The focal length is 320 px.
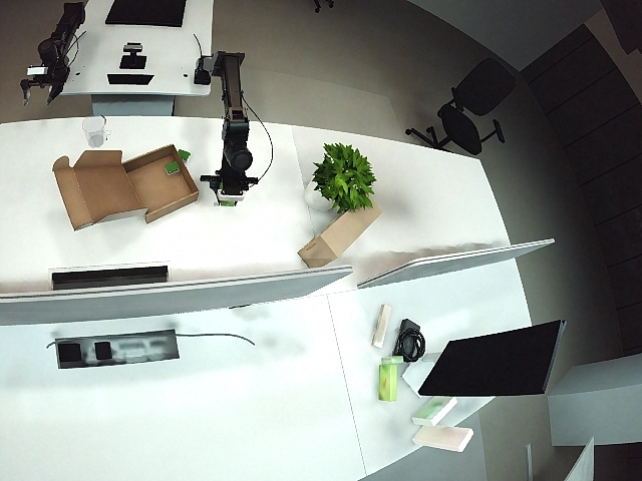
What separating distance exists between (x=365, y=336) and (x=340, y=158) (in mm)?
623

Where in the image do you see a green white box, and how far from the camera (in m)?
(434,410), 1.045 m

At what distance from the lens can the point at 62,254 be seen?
2.405 ft

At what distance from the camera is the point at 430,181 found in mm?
1602

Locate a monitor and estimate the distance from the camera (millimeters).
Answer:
[486, 362], 878 millimeters

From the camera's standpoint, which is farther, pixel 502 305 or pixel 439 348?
pixel 502 305

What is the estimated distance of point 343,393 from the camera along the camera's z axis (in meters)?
1.001

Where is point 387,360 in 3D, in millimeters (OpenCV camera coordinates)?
(237, 426, 1075)

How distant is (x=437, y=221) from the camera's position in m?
1.517

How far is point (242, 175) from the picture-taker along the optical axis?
2.966ft

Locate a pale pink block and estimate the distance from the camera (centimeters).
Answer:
(438,434), 98.0 centimeters

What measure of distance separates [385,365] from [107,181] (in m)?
1.073

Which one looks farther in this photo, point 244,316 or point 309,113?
point 309,113

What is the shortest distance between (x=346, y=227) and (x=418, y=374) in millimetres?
656

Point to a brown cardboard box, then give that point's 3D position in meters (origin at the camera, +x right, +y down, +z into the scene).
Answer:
[110, 186], at (-0.597, -0.152, 0.773)

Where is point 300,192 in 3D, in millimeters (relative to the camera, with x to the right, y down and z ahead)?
(-77, -178, 1193)

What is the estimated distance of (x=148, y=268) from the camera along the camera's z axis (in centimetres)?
85.7

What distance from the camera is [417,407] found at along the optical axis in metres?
1.112

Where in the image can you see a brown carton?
[312, 256]

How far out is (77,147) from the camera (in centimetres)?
83.9

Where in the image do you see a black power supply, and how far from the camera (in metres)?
[406,336], 1.114 metres

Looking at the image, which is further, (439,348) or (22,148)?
(439,348)

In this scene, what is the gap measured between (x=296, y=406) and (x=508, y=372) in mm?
647
